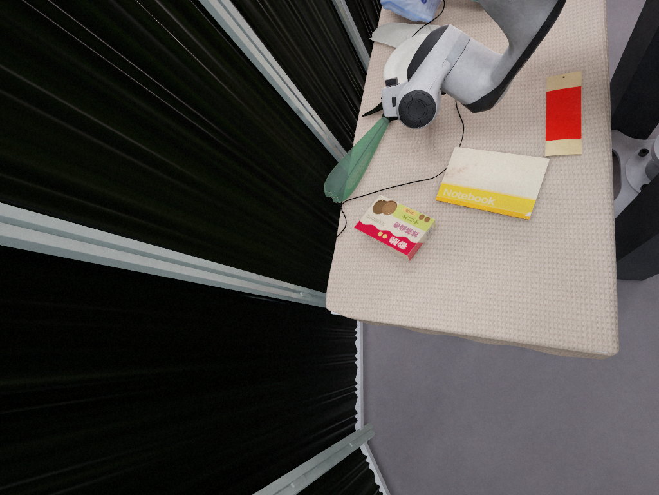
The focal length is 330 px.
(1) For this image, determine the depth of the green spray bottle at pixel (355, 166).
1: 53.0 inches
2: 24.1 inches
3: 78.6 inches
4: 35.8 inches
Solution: 4: 35.8 inches
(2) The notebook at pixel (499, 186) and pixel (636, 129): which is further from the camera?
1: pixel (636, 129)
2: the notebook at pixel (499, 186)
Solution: 1: pixel (636, 129)
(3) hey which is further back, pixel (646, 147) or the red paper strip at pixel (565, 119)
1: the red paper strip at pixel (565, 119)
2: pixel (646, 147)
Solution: 2: pixel (646, 147)
